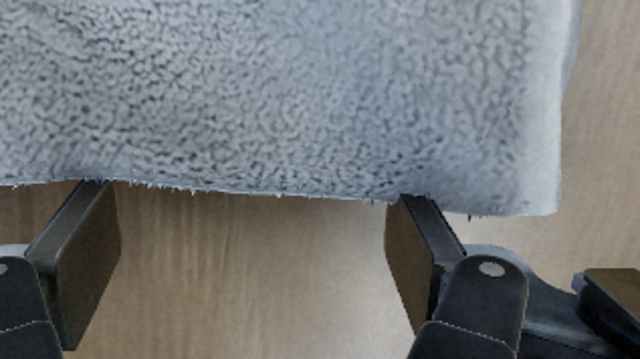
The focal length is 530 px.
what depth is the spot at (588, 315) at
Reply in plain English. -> It's 8.8 cm away.
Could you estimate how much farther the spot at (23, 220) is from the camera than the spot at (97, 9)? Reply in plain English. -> The spot at (23, 220) is 3.7 cm farther back.
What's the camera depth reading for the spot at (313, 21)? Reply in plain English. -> Looks like 10.6 cm.
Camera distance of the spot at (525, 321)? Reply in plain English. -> It's roughly 8.9 cm from the lens.
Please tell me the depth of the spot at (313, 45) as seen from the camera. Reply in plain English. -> About 11.0 cm.
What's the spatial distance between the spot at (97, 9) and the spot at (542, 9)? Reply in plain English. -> Roughly 9.3 cm in a straight line.
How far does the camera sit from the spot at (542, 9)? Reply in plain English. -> Maybe 11.1 cm.
